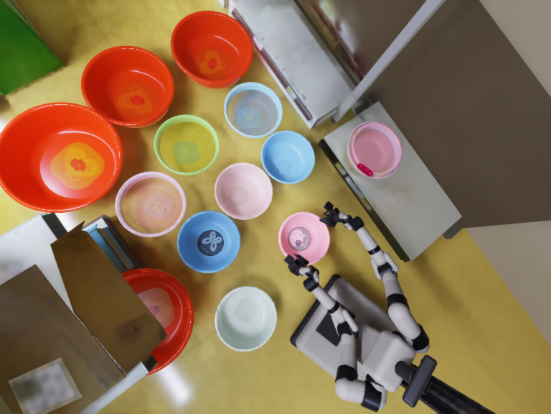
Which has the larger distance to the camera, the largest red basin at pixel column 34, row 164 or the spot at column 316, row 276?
largest red basin at pixel column 34, row 164

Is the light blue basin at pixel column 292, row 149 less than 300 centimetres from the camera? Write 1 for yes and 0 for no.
1

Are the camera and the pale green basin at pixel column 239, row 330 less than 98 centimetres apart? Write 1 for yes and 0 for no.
0

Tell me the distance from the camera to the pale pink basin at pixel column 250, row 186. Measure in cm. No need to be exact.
177

